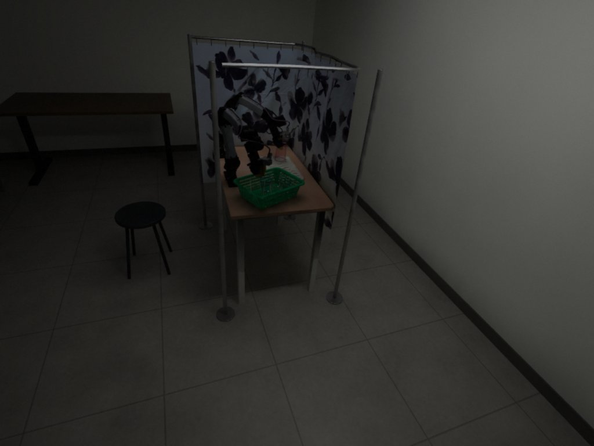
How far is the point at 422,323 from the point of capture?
7.340ft

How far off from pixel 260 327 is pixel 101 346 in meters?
0.913

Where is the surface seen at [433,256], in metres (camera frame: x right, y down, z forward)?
(1.061, 0.260, 2.584)

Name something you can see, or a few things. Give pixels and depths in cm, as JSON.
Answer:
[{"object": "green basket", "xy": [247, 195], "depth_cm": 189.4}]

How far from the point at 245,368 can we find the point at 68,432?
84.6cm

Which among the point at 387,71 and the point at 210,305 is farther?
the point at 387,71

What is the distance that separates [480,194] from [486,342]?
37.80 inches

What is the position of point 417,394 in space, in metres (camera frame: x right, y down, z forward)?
(0.664, 0.938, 1.819)

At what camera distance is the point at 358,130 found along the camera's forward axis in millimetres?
3389

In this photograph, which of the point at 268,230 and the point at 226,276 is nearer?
the point at 226,276

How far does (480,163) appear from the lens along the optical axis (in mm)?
2080

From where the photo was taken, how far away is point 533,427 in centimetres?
171.8

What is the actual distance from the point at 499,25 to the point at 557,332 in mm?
1708

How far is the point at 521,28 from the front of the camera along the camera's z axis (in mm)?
1747

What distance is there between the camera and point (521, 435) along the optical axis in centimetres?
168.1

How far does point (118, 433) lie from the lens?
1.539m

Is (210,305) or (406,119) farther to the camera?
(406,119)

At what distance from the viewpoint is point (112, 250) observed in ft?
8.544
